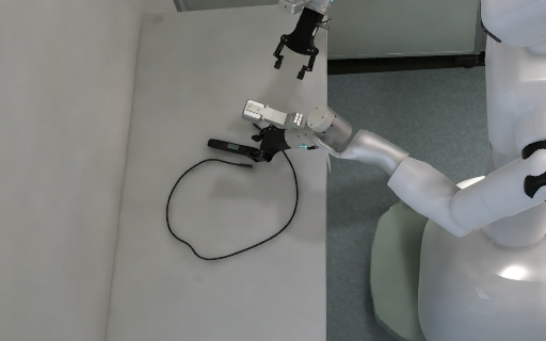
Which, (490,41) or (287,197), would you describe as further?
(287,197)

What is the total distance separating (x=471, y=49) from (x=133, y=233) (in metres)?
1.433

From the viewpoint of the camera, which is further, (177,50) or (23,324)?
(177,50)

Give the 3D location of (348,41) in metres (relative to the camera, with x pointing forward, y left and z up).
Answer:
(2.971, -0.248, 0.428)

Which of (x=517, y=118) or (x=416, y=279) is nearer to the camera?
(x=517, y=118)

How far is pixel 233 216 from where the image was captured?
6.757 feet

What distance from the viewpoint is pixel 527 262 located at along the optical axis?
7.329 feet

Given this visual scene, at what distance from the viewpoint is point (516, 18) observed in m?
1.451

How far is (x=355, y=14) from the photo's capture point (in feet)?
9.331

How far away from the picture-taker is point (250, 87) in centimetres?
222.2

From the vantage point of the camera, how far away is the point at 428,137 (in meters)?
2.924

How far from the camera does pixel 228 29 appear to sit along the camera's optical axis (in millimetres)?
2318

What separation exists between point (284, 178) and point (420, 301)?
2.108 ft

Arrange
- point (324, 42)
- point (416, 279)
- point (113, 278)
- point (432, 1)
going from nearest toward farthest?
point (113, 278) → point (324, 42) → point (416, 279) → point (432, 1)

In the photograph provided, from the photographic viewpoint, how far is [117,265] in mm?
2044

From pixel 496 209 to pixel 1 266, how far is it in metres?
0.886

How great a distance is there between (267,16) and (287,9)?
420mm

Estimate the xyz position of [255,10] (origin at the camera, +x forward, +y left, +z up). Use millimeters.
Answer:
(2335, 46, 417)

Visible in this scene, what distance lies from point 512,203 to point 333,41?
57.29 inches

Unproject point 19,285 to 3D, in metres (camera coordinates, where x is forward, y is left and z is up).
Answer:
(1.544, 0.435, -0.197)

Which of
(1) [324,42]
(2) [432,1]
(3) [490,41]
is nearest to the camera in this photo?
(3) [490,41]

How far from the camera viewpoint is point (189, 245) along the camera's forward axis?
200.9 centimetres

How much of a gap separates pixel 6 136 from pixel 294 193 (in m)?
0.745
